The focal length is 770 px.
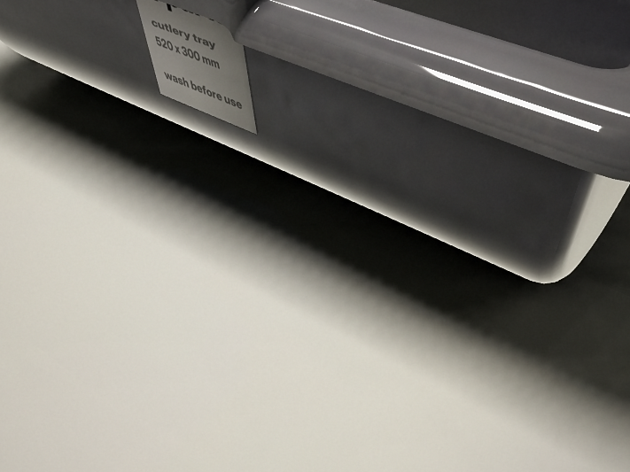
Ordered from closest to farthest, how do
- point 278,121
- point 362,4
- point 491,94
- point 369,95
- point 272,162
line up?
point 491,94 < point 362,4 < point 369,95 < point 278,121 < point 272,162

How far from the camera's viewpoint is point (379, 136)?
21.7cm

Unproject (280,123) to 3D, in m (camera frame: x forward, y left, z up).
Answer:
(0.241, 0.011, 0.035)

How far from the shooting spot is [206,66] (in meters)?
0.243

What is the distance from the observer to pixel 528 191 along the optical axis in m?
0.197

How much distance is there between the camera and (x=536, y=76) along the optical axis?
0.522 feet

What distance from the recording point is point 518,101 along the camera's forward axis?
0.508 feet

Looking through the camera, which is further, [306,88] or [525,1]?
[525,1]

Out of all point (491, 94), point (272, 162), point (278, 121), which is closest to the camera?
point (491, 94)

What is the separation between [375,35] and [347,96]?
0.043 m

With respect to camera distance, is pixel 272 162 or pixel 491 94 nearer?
pixel 491 94

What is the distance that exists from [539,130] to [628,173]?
0.061 ft

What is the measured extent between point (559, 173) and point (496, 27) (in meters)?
0.121

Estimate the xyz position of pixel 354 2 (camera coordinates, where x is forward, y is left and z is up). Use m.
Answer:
(0.185, -0.009, 0.056)

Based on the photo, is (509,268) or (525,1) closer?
(509,268)

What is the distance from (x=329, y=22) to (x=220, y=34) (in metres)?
0.062

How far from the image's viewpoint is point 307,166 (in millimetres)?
248

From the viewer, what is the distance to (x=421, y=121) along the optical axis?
204 mm

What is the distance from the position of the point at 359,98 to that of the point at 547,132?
0.234 ft

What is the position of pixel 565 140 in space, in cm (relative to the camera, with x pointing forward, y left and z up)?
(15.0, -4.9, 1.9)

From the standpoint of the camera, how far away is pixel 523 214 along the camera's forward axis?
0.204 m

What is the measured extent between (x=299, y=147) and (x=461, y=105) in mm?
89

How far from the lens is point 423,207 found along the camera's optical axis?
22.6 centimetres
